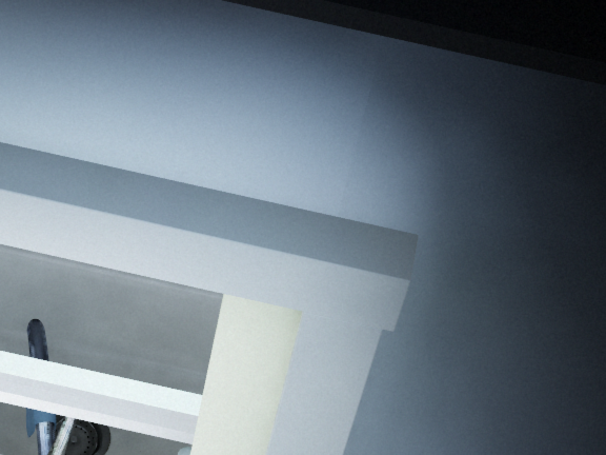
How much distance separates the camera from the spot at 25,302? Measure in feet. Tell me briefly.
Depth: 12.6 ft.

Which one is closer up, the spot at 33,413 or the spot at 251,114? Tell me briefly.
Pretty sure it's the spot at 251,114.

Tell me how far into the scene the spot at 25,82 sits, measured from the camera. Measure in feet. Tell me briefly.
7.3 ft or so.

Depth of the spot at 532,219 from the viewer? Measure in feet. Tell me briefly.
Estimated at 7.5 ft.

